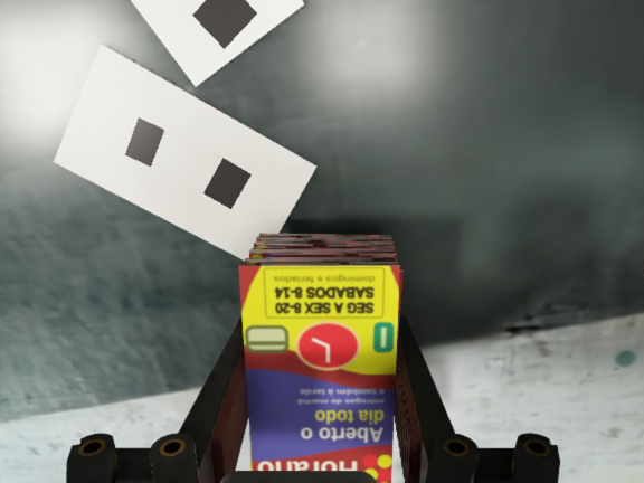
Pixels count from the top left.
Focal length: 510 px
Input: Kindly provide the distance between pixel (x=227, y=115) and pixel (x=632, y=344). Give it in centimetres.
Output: Around 20.3cm.
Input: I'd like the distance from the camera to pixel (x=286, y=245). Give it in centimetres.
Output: Around 18.3cm.
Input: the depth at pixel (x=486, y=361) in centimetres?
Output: Around 23.4cm.
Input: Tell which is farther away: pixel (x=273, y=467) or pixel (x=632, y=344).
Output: Pixel (x=632, y=344).
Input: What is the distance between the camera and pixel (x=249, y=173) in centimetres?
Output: Around 20.4cm.
